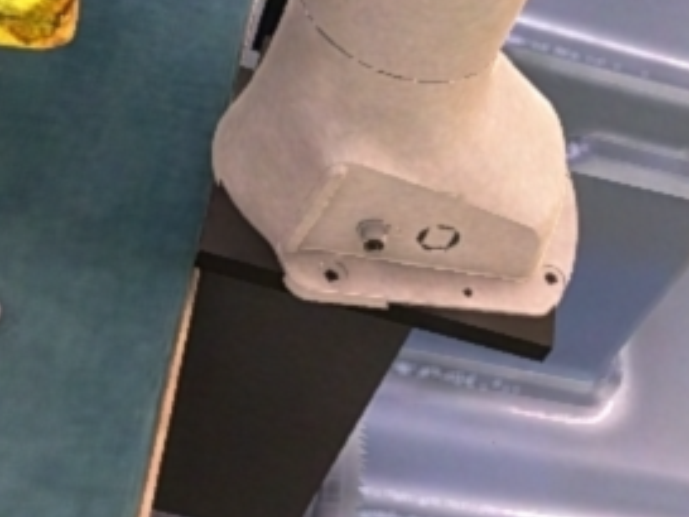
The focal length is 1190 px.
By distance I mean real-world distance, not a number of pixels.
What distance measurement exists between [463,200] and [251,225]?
0.120 metres

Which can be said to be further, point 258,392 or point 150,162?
point 258,392

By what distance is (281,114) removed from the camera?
24.37 inches

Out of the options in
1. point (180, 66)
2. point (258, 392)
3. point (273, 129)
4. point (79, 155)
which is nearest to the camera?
point (273, 129)

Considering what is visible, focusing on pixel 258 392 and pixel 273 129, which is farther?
pixel 258 392

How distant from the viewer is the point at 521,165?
63.3 cm

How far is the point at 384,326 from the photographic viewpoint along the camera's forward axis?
0.704 m

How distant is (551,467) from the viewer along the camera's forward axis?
1.061 m

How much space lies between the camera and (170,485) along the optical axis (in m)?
0.906

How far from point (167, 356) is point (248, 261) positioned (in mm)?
66

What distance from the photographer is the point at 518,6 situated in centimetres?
55.2

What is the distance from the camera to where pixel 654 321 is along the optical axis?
1.186m

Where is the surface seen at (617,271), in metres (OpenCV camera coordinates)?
(0.223, 0.011, 0.964)

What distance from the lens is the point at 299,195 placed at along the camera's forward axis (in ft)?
2.051

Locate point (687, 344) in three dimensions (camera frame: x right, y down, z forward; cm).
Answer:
(34.4, 8.7, 118.0)

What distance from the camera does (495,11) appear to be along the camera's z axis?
538 mm

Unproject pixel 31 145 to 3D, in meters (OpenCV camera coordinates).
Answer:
(-0.170, -0.064, 0.674)

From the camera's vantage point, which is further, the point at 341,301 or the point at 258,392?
the point at 258,392

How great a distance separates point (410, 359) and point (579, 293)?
16.9 centimetres

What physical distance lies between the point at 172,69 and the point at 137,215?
11.2 centimetres

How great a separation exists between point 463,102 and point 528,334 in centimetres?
15.1

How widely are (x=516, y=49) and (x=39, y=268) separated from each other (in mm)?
352

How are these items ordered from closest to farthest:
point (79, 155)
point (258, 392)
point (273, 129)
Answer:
1. point (273, 129)
2. point (79, 155)
3. point (258, 392)
